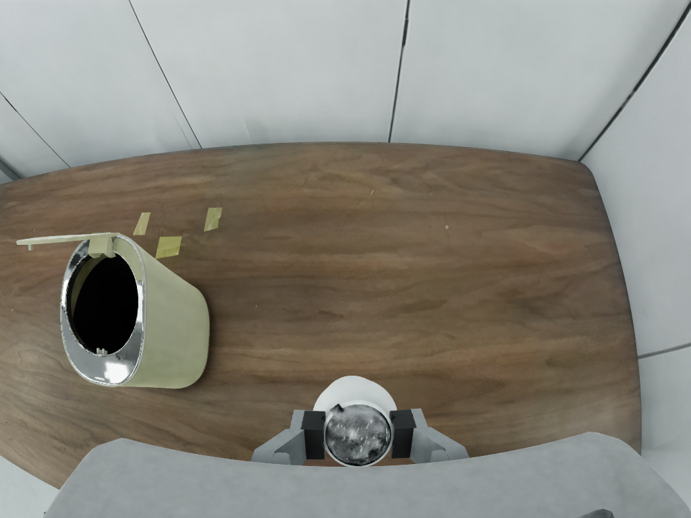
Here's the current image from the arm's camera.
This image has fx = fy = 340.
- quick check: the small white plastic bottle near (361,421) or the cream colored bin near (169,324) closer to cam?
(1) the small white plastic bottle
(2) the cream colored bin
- (1)
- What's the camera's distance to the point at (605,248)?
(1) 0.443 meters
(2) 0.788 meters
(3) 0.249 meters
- (1)
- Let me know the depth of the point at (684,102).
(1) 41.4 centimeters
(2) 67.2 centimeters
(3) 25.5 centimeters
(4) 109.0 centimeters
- (3)
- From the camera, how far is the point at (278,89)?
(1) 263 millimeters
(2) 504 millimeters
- (2)
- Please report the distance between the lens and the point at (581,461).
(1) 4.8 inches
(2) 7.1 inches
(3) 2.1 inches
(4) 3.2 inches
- (4)
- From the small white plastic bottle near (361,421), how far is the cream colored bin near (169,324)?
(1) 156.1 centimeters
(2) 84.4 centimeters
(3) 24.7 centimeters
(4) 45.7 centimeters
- (3)
